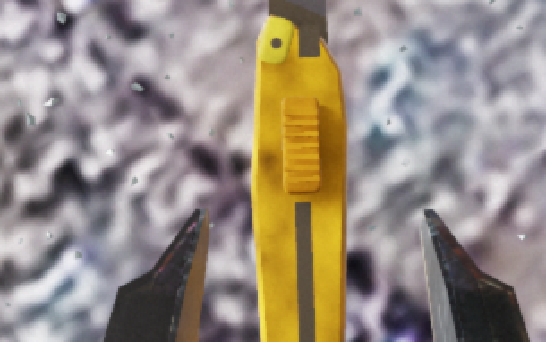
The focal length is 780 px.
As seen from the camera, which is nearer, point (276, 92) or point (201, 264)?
point (201, 264)

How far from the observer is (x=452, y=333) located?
0.136 metres

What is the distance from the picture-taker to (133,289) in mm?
144

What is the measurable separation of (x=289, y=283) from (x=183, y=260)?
5.6 centimetres

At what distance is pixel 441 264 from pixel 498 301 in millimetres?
15

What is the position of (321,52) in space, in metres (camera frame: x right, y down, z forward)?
(0.013, -0.033, 0.213)

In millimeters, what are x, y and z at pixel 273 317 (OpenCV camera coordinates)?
(0, 38, 202)

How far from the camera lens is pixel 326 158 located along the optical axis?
20.9 centimetres

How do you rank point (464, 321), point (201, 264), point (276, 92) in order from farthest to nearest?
point (276, 92)
point (201, 264)
point (464, 321)

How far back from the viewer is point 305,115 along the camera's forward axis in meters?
0.206

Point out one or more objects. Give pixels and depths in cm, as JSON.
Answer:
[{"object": "yellow utility knife", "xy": [281, 201], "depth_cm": 20.7}]

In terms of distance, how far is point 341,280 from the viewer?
8.01 inches

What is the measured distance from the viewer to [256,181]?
0.208 m

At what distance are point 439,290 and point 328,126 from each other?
2.84 inches

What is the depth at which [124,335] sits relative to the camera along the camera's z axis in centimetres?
13.5

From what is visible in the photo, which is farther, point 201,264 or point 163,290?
point 201,264

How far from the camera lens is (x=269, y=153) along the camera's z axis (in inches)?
8.25
